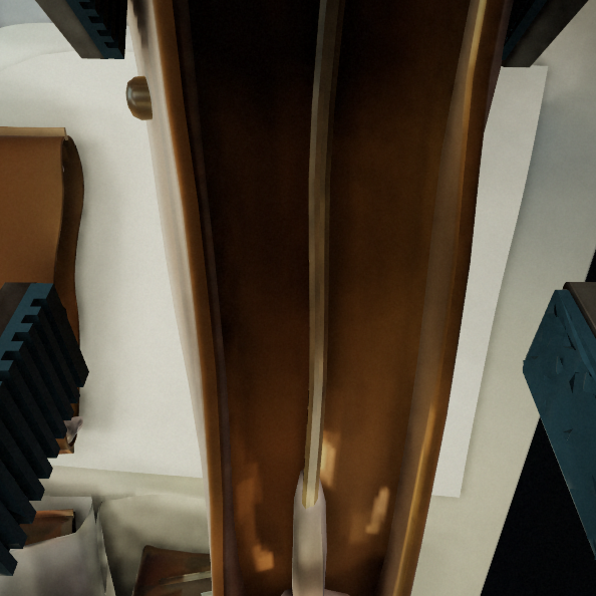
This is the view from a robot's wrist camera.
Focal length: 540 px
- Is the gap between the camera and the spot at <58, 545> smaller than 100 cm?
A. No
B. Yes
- B
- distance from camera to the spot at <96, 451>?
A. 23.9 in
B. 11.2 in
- A
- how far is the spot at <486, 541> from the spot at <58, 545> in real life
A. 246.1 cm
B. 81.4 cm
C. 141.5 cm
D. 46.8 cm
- D
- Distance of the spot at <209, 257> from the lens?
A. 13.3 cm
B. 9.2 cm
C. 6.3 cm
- B
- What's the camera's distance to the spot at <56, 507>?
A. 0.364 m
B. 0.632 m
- B
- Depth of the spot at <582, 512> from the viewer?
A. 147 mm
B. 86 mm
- B
